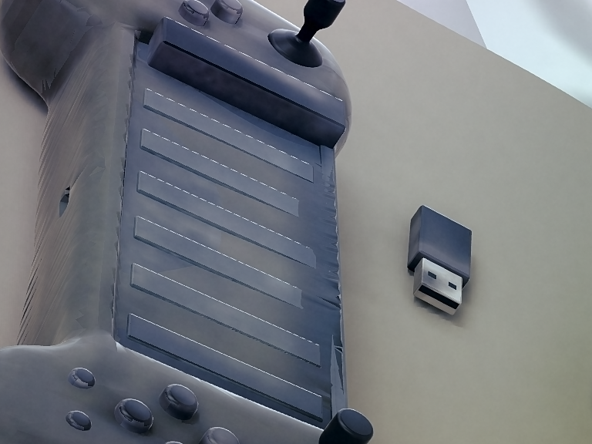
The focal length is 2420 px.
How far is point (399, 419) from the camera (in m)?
0.568
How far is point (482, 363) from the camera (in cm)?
60.6
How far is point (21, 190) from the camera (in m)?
0.560
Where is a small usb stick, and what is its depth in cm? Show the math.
Position in the image: (445, 271)
Endpoints: (407, 257), (470, 262)
Apparent size = √((470 - 407)² + (262 - 257)²) = 63 px
Real size ≈ 1.7 cm
Depth = focal length × real size / apparent size = 2420 × 1.7 / 63 = 65.3 cm
